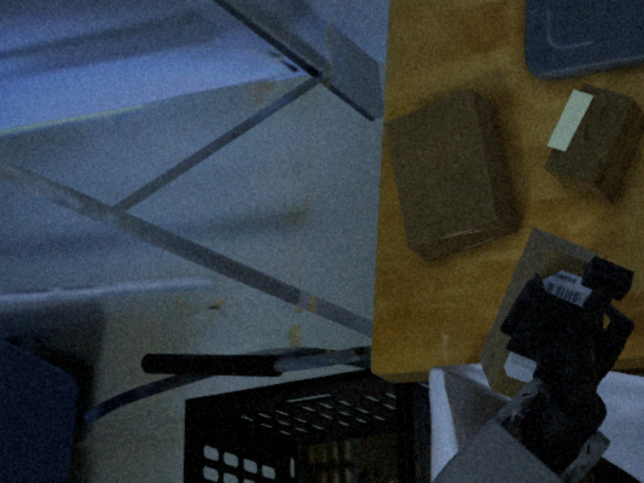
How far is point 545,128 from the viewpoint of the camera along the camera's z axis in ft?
6.005

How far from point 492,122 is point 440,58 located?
14.8 centimetres

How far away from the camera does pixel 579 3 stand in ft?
6.038

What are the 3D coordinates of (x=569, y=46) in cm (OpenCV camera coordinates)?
(32.0, -25.2, 182.8)

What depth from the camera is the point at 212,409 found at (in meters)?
2.082

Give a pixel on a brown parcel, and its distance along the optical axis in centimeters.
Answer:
[433,146], 183.3 centimeters

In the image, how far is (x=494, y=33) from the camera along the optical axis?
1.916 m

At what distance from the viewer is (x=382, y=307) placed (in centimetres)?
187.3

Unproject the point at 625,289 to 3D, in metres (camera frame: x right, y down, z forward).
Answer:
(0.292, 0.046, 1.362)

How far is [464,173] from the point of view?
179.7 cm

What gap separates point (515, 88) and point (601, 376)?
554 mm

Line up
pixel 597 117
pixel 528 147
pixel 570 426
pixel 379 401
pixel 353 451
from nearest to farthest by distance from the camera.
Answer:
1. pixel 570 426
2. pixel 597 117
3. pixel 528 147
4. pixel 379 401
5. pixel 353 451

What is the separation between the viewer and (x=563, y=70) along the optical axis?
1.821 metres

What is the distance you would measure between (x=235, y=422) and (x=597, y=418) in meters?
0.942

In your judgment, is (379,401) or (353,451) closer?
(379,401)

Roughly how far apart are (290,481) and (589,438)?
40.74 inches

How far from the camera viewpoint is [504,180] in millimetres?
1817

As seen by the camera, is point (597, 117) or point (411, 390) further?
point (411, 390)
